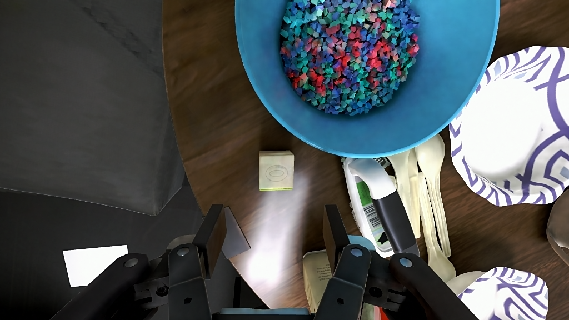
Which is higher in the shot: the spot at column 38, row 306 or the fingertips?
The fingertips.

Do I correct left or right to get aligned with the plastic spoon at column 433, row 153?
Right.

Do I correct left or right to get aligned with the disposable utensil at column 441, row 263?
Right.

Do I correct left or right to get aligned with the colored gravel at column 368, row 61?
Right.

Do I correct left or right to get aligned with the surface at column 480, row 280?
Right.

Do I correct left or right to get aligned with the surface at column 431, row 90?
Right.

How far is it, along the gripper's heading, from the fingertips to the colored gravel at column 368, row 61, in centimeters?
Around 8.9 cm.

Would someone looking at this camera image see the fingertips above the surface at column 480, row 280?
Yes.

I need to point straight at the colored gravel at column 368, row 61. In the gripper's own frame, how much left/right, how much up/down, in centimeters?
Right: 7.6 cm; up: 9.1 cm.

